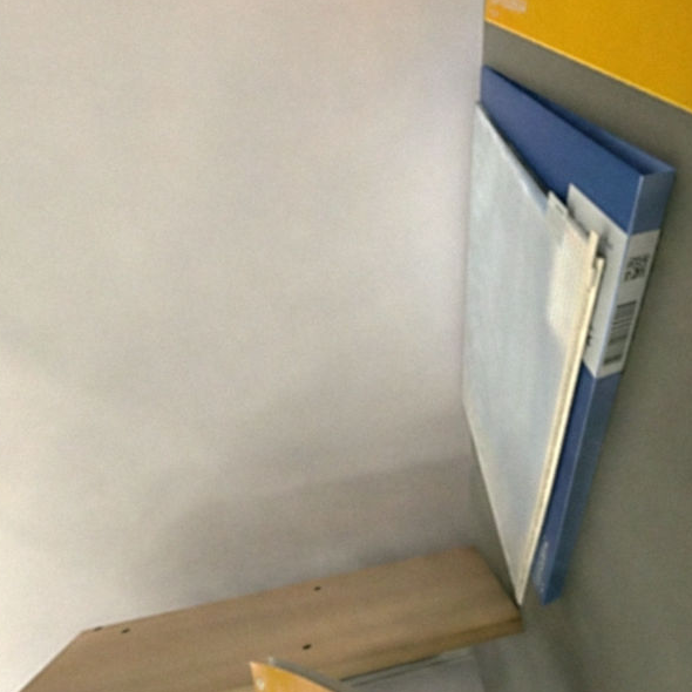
Seen from the camera, the surface at x=644, y=233 lies at a depth of 170 mm.
The real-world distance between the translucent binder at pixel x=510, y=297 and the blue binder at pixel x=577, y=177 is approximately 123 mm.
Of the blue binder at pixel x=577, y=177 and the translucent binder at pixel x=510, y=297, the camera is farther from the translucent binder.
Relative to the camera, the surface at x=216, y=310 sits at a depth of 492 mm.
The surface at x=679, y=87 has a depth from the camera of 127 mm.
From the viewpoint of this photo, the surface at x=621, y=682 is 266 mm away.
Of the surface at x=466, y=81 and the surface at x=597, y=577, the camera is farther from the surface at x=466, y=81.
Seen from the camera, the surface at x=441, y=294 lies at a depth of 495 mm.
